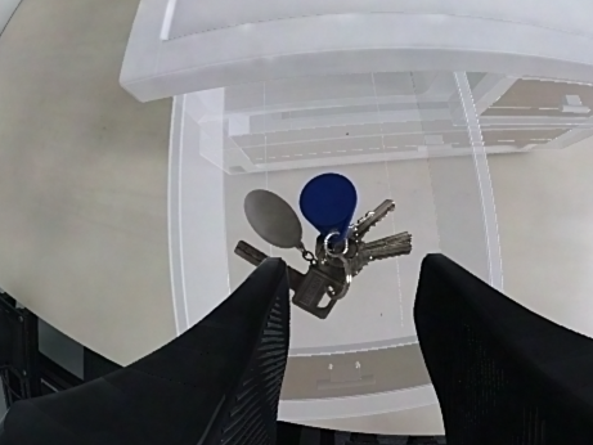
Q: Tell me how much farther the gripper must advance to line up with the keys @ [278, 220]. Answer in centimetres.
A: Roughly 8.7 centimetres ahead of the tips.
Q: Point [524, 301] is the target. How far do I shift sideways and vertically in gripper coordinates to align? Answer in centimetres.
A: The gripper should go 22.9 centimetres to the right and 18.0 centimetres down.
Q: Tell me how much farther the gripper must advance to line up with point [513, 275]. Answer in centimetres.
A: Roughly 20.1 centimetres ahead of the tips.
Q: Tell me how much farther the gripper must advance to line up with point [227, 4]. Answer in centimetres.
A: Roughly 6.9 centimetres ahead of the tips.
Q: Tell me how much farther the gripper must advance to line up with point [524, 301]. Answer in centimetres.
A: Roughly 18.4 centimetres ahead of the tips.
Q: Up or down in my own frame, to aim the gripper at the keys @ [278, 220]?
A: Go down.
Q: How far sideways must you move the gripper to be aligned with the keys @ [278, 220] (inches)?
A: Just about 1.4 inches to the left.
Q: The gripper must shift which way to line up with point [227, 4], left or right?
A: Point [227, 4]? left.
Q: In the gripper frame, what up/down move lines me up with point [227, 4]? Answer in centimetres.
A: Move 9.1 centimetres up.
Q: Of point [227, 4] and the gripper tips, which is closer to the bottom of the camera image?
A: The gripper tips are closer to the bottom edge than point [227, 4].
